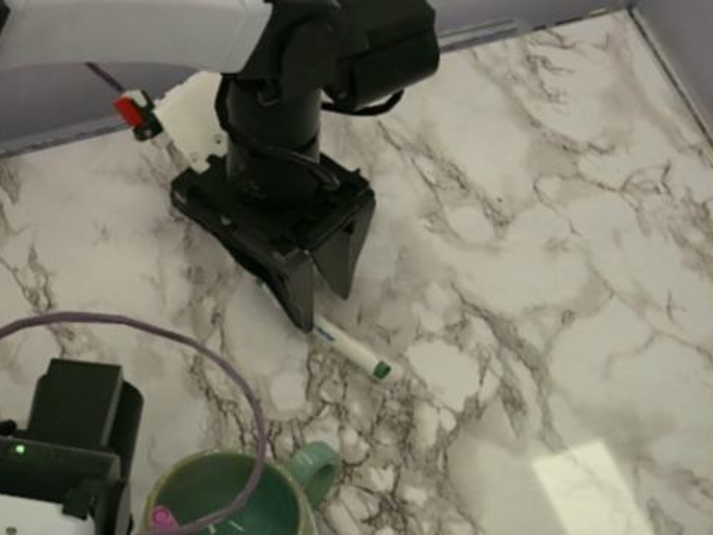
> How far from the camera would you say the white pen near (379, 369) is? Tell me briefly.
Roughly 1.44 m.
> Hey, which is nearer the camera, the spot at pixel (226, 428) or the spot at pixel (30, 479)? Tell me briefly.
Should be the spot at pixel (30, 479).
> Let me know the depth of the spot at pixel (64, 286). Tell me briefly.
Looks like 1.48 m.
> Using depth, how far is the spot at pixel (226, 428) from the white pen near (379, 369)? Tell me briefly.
About 0.11 m, straight-line.
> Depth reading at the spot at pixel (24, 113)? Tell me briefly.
I'd estimate 1.58 m.
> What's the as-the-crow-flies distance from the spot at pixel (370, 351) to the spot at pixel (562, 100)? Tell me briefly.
About 0.28 m.
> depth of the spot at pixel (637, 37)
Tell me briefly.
1.65 m from the camera.
